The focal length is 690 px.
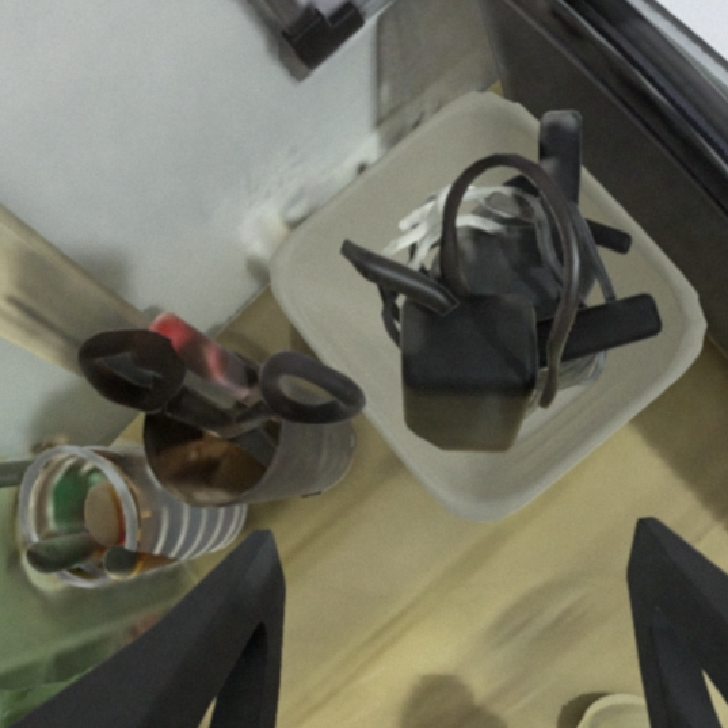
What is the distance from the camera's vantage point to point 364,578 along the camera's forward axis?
0.345 m

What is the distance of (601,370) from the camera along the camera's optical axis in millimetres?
312

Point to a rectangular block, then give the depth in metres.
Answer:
(452, 406), 0.218 metres

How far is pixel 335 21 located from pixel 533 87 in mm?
80

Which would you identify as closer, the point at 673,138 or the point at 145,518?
the point at 673,138

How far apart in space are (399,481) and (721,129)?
23.6cm

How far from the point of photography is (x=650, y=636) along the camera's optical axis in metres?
0.093

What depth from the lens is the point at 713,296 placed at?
24.8 cm

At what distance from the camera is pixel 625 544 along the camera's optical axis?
31.3cm

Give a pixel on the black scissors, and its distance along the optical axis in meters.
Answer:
(174,372), 0.227 meters

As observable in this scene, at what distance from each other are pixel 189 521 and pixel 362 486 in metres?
0.093

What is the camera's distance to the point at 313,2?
21.5cm

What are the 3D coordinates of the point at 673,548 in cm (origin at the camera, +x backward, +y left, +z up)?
(-8.8, -4.3, -2.6)

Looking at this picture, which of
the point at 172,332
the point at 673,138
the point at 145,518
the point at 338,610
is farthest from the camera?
the point at 338,610

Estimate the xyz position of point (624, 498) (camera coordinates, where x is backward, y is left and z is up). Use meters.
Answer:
(-0.315, -0.125, -0.066)

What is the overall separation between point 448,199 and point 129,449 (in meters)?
0.183

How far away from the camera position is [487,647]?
326mm

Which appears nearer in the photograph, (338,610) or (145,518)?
(145,518)

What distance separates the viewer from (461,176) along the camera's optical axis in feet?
0.589
